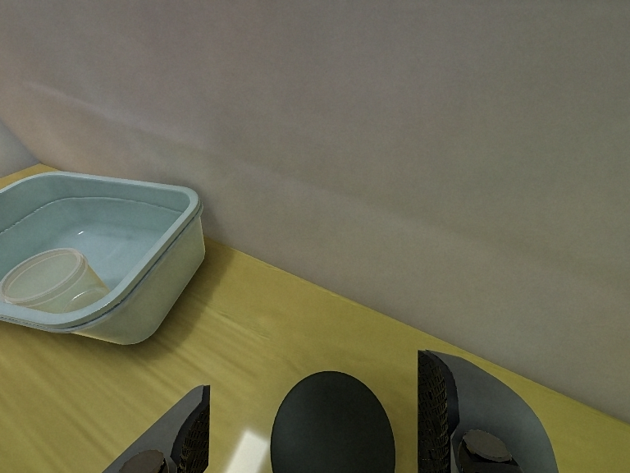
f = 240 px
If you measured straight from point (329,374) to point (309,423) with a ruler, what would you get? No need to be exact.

1 in.

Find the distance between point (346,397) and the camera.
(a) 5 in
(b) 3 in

a

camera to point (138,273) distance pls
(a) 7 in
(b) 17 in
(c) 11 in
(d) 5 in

a

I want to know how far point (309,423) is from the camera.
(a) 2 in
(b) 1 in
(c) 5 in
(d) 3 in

c

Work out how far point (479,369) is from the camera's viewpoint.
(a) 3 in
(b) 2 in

a

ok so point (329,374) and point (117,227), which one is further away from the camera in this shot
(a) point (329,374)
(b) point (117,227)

b

